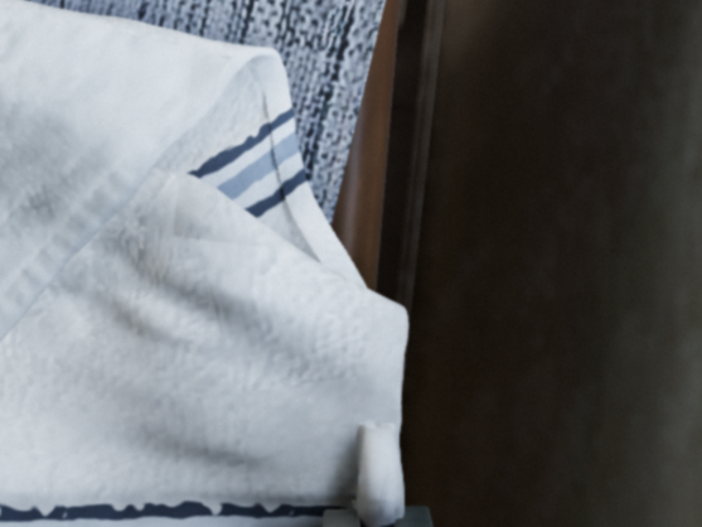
> What's the camera's distance to the surface at <449, 126>? Round it.
63 cm
> Can you tell if the surface at <63, 32> is closer to the camera than the surface at <669, 339>? Return a boolean.
true
> the depth at the surface at <479, 295>? Round it.
44 cm
> Is the surface at <546, 6> at a shallower depth than the surface at <260, 449>? Return a boolean.
false
> Does the surface at <388, 504> sit beyond the 20 cm mark from the camera? Return a boolean.
false
> Estimate how far the surface at <260, 449> lies from the surface at <63, 32> in the physical scene. Round it.
9 cm
